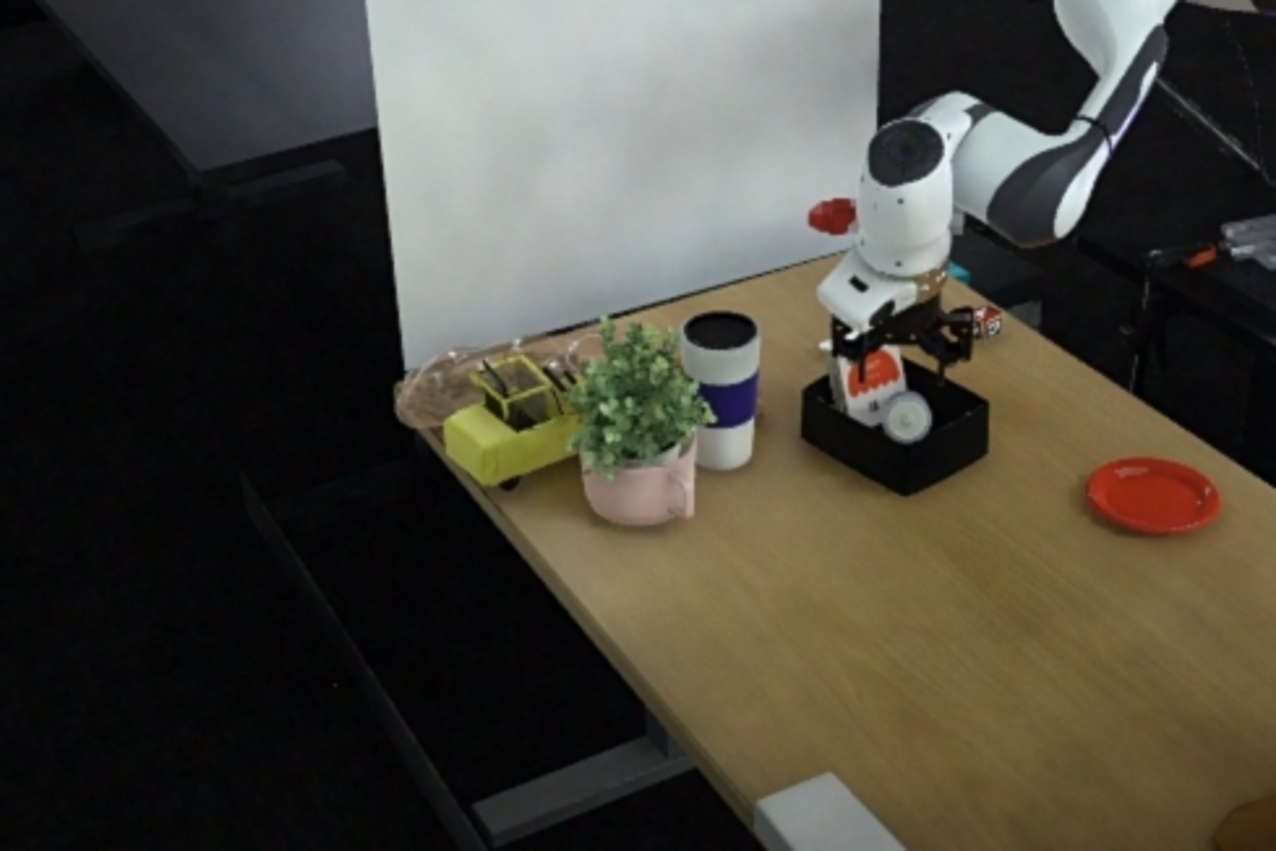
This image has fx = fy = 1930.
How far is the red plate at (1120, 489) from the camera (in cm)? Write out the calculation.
Actual size ≈ 13.5 cm
Edge pixels: (1086, 494), (1217, 494)
Apparent size = 1217 - 1086 = 131 px
Distance from the camera = focal length * actual size / apparent size = 1930 * 13.5 / 131 = 198.9 cm
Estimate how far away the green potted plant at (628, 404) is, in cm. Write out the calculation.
Actual size ≈ 14.3 cm
Edge pixels: (602, 342), (655, 467)
Apparent size = sqrt((655 - 602)^2 + (467 - 342)^2) = 136 px
Distance from the camera = focal length * actual size / apparent size = 1930 * 14.3 / 136 = 202.9 cm
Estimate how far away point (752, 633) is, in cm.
190.1
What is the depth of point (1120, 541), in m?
1.986
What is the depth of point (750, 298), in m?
2.485
